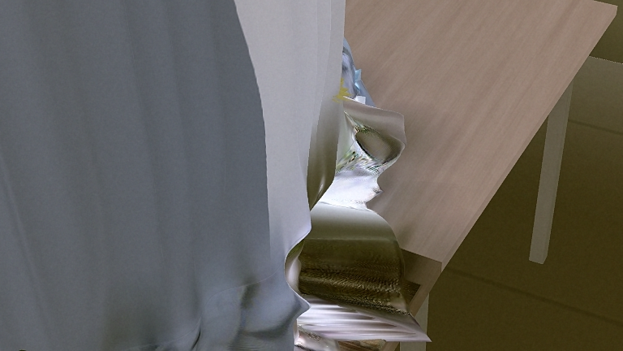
Q: Tell me how far into the scene the spot at (x=340, y=90) sits, measured from the camera. Report lengths in feet. Round it. Digits only.
A: 5
Q: what is distance of the spot at (x=345, y=88) to the camera
Report lengths in feet. Round it. Digits only.
A: 5
Q: The spot at (x=356, y=71) — depth in feet? Round it. Digits only.
A: 7
